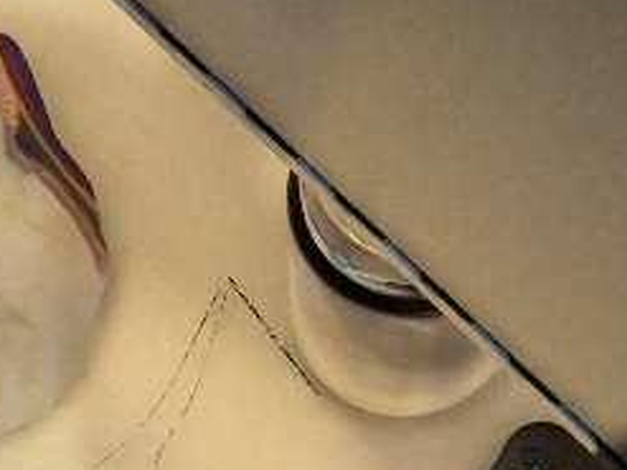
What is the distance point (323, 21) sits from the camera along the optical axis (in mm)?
1226

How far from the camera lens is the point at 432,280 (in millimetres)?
1385

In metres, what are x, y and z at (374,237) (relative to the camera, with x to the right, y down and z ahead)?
(0.018, 0.001, 1.389)

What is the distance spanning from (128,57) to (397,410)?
6.87 inches

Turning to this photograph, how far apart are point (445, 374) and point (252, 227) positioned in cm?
12.7

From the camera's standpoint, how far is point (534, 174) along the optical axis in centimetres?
117.7

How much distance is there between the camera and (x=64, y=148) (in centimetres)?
181.8

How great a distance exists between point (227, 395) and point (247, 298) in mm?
38

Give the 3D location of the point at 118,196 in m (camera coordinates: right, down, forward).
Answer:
(-0.074, -0.014, 1.814)

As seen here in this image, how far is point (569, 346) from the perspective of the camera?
1.307m

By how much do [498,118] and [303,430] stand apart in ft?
2.116

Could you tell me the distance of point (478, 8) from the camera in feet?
3.576

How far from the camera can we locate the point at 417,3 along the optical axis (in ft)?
3.713

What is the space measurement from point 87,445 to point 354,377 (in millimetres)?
117

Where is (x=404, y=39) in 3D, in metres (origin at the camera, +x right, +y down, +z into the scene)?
(0.022, -0.048, 1.171)

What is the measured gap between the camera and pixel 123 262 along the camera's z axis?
1808 mm

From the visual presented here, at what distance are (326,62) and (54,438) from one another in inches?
21.82

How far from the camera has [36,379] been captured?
1787 millimetres
